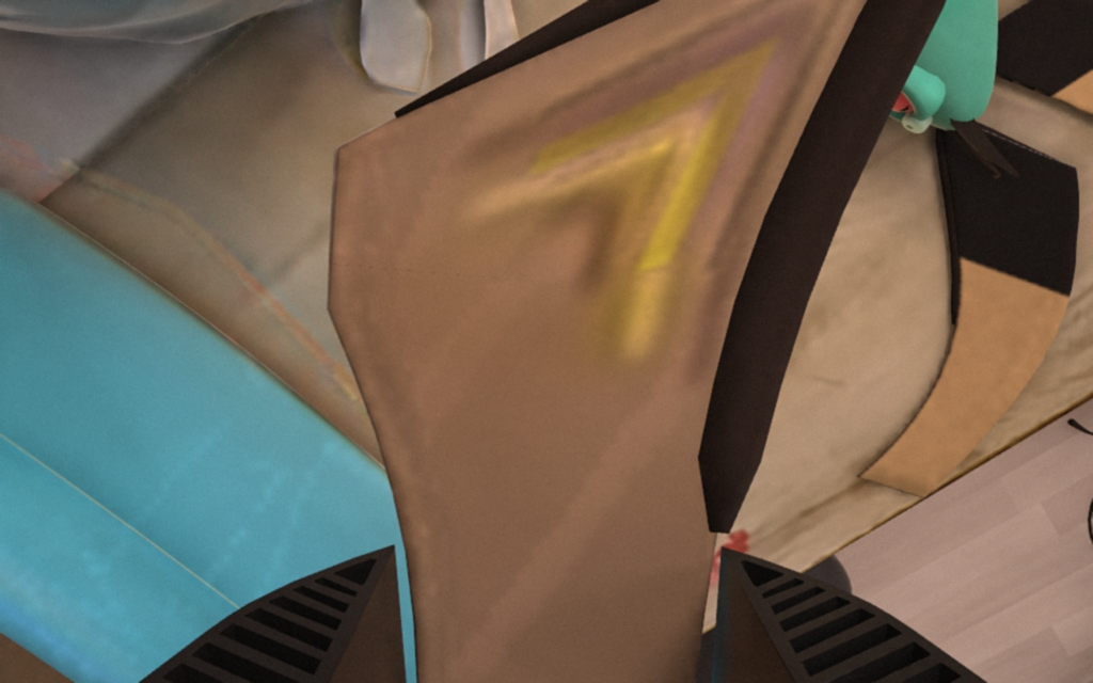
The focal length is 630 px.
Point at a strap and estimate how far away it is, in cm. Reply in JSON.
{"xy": [1016, 314], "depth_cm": 27.6}
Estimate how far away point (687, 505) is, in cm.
7.9
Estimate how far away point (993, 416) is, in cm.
28.8
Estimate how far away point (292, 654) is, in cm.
6.5
